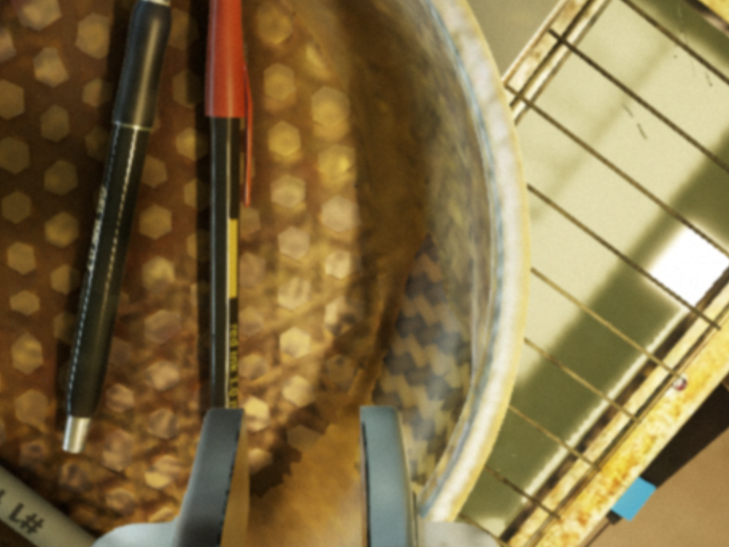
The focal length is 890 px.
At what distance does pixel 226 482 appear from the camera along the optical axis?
13.4cm

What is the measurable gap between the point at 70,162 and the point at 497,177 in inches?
5.01

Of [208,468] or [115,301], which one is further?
[115,301]

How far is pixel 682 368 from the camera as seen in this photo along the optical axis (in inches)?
15.14

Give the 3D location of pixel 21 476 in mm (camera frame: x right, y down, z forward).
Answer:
(-105, 62, 269)

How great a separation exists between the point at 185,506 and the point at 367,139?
0.454 feet

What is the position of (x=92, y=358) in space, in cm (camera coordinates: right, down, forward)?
(-7.7, 2.4, 24.9)

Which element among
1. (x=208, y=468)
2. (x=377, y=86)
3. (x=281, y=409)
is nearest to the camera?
(x=208, y=468)

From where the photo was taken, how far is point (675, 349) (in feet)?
1.486

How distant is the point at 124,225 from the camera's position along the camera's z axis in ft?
0.799

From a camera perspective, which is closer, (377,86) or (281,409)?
(377,86)

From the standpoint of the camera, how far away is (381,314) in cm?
25.5

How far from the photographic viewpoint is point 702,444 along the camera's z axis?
1.377 metres

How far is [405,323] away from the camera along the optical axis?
254 millimetres

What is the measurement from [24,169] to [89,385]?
65 millimetres

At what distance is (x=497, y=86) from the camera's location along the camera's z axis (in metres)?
0.191

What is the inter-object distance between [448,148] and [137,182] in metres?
0.086
